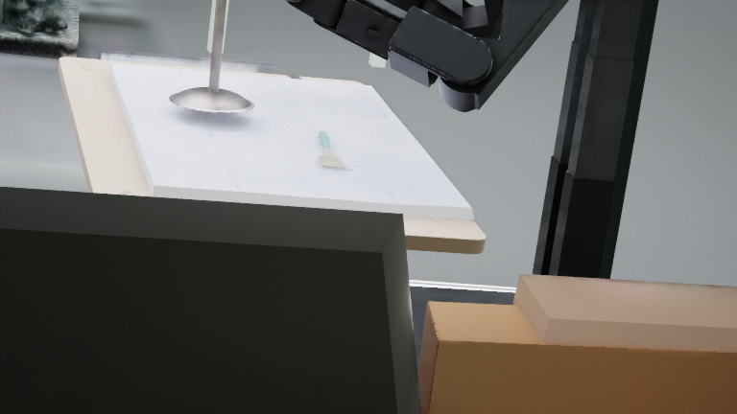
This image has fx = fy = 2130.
Prompt: Estimate the distance that separates the green handled cream spatula seen at x=325, y=142 and the spot at x=226, y=77. Answer in meters. Use a full sentence.
Response: The distance separating the green handled cream spatula seen at x=325, y=142 and the spot at x=226, y=77 is roughly 0.47m.

Prompt: How far away from the viewer does the metal utensil stand seen at x=232, y=101 sit in meters? Use a full sentence.
Response: Relative to the camera, the metal utensil stand seen at x=232, y=101 sits at a depth of 3.66m.

Prompt: Work out how far the green handled cream spatula seen at x=325, y=142 is from the camera's viewpoint. Answer in meters. Use a full sentence.
Response: Seen from the camera, the green handled cream spatula seen at x=325, y=142 lies at a depth of 3.61m.

